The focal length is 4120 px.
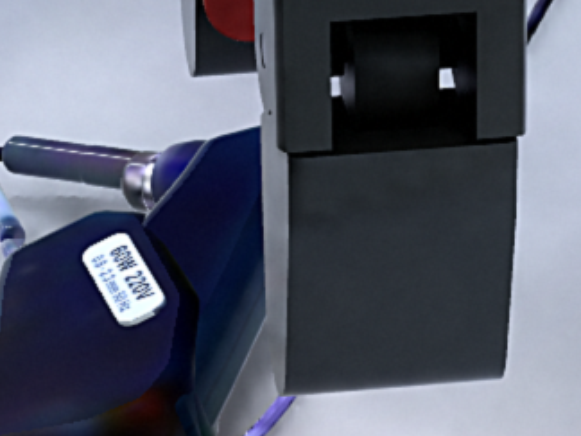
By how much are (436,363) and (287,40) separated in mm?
70

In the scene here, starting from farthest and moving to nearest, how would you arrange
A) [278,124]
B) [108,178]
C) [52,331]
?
1. [108,178]
2. [52,331]
3. [278,124]

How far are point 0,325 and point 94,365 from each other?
34 mm

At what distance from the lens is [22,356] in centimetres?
86.0

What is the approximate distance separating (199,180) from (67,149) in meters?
0.059

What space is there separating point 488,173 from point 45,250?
0.787ft

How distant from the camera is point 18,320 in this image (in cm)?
87.2

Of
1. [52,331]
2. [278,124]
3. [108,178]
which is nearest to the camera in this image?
[278,124]

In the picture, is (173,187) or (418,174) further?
(173,187)

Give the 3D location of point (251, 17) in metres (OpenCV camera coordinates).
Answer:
(-0.007, -0.039, 0.796)

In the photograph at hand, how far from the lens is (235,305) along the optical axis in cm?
86.0

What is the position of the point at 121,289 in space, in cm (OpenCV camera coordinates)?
(-3.6, 1.5, 86.7)

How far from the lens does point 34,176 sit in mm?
955

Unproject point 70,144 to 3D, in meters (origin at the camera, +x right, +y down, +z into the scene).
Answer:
(-0.050, -0.017, 0.946)

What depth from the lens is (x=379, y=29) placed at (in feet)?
2.182

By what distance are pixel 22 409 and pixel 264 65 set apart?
0.187 m

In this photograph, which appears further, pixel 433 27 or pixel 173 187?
pixel 173 187

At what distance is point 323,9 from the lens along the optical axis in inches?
25.69

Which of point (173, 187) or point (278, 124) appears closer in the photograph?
point (278, 124)

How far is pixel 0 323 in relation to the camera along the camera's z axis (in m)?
0.874

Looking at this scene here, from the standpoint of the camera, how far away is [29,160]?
0.952 meters

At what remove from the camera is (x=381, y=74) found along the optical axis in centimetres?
66.6

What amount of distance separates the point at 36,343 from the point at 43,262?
3.2 cm
